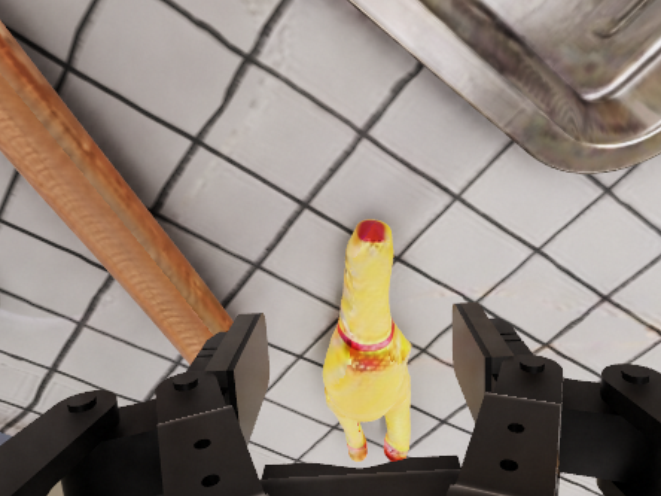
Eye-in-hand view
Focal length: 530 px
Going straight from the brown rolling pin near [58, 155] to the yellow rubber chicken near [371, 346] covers 14 centimetres.
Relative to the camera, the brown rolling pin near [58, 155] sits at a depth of 18 centimetres.
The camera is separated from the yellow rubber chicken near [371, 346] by 22 centimetres.
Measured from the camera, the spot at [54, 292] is 24 centimetres away.
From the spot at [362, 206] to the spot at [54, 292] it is 14 centimetres.
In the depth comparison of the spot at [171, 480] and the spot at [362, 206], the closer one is the spot at [171, 480].
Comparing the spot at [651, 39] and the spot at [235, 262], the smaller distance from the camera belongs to the spot at [651, 39].
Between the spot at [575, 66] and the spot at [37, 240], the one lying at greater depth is the spot at [37, 240].
